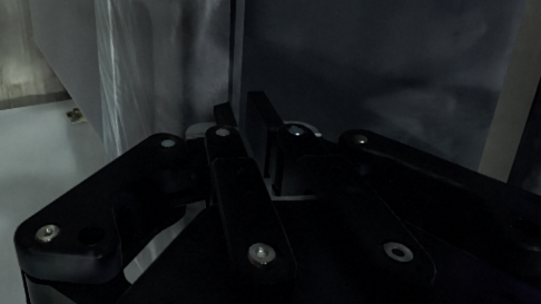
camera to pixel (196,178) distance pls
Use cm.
12.2
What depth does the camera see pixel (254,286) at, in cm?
7.3
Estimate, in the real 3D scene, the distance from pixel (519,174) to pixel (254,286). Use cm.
13.8
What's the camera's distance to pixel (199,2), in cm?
12.9
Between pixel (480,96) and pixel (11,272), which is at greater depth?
pixel (480,96)
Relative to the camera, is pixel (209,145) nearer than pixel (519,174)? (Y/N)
Y
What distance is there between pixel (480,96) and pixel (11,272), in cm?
59.5
